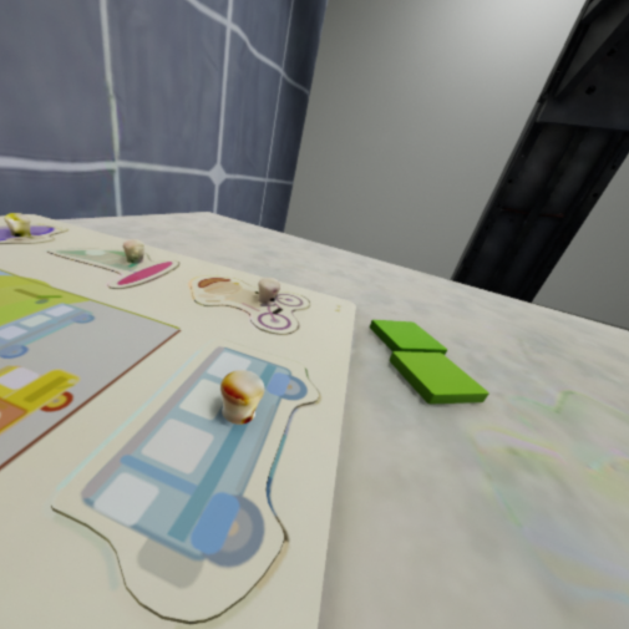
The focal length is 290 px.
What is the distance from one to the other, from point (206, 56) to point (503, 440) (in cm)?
43.6

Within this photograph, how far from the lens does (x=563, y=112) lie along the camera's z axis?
50.4 cm

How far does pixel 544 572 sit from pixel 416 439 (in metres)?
0.034

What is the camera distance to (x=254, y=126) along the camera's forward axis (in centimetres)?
44.5

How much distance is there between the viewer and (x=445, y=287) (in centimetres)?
26.3

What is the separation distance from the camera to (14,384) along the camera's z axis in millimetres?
56

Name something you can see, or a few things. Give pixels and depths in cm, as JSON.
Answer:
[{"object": "green square", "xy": [426, 378], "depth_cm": 11.3}]

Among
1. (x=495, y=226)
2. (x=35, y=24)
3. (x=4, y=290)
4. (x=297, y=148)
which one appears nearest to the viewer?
(x=4, y=290)

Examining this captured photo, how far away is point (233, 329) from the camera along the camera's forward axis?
4.07 inches

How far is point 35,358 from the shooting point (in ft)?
0.211

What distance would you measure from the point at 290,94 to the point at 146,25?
31.5cm

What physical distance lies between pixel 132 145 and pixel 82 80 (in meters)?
0.060

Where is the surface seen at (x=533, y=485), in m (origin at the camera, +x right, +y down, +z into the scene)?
(0.056, 0.046, 0.088)

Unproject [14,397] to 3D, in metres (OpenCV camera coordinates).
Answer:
(-0.069, 0.019, 0.053)

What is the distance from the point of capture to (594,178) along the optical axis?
55.6 cm

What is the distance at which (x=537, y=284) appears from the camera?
0.618 meters

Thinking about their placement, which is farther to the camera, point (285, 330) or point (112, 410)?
point (285, 330)

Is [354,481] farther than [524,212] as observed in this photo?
No
